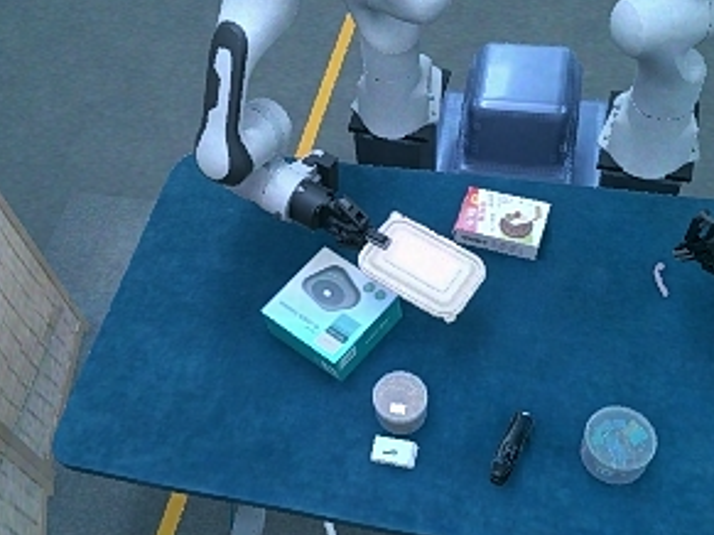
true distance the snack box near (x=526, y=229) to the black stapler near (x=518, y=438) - 0.40 metres.
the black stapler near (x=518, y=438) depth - 1.28 metres.
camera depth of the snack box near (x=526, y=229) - 1.51 metres.
